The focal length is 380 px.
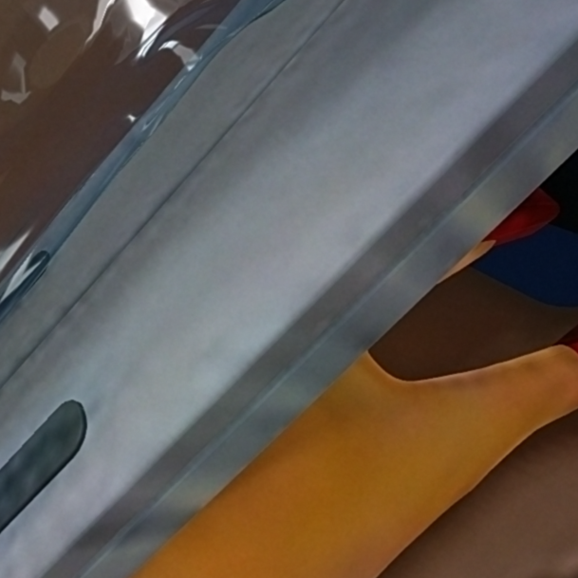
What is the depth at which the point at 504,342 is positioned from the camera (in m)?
0.094

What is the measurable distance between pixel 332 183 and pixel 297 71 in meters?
0.022

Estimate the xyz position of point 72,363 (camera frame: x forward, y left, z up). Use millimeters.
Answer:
(42, 27, -9)

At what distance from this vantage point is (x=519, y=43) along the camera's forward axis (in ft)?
0.121

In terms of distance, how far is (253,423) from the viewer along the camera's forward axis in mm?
36

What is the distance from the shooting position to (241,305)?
3.5 centimetres

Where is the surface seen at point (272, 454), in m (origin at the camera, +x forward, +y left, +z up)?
(0.044, 0.002, -0.020)

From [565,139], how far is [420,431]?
0.121 feet

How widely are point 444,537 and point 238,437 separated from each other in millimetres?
56

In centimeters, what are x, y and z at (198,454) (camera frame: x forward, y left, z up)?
(3.4, 0.9, -1.6)

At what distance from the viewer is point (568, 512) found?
71 millimetres

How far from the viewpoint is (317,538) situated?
0.043 metres

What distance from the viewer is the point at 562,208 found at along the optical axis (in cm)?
7.3

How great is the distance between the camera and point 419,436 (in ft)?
0.186

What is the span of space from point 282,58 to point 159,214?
26mm

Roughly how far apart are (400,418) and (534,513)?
3.5 centimetres

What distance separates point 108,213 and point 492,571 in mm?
87

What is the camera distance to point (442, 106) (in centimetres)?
3.7
